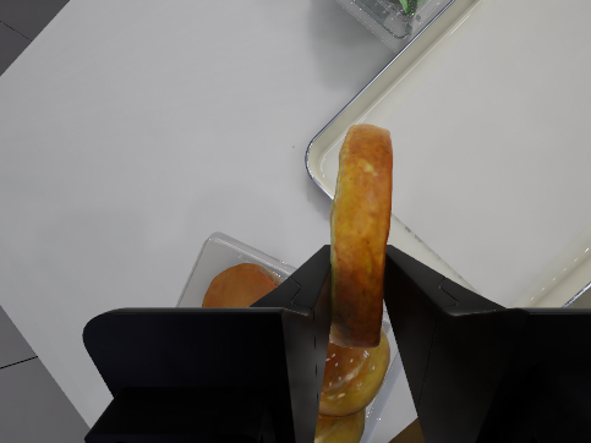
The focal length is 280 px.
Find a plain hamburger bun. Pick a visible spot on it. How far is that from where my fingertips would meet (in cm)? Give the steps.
Where the fingertips would meet: at (356, 257), depth: about 11.3 cm
Plain hamburger bun: at (355, 253), depth: about 8.4 cm
Forward = object depth - fingertip depth = 8.4 - 11.3 = -2.9 cm
Right of the fingertips: about -0.3 cm
Down from the fingertips: about -0.2 cm
Straight-line distance = sqrt(forward^2 + right^2 + down^2) = sqrt((-2.9)^2 + (-0.3)^2 + (-0.2)^2) = 2.9 cm
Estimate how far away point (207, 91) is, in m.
0.303
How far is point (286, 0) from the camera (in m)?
0.296
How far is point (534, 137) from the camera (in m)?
0.260
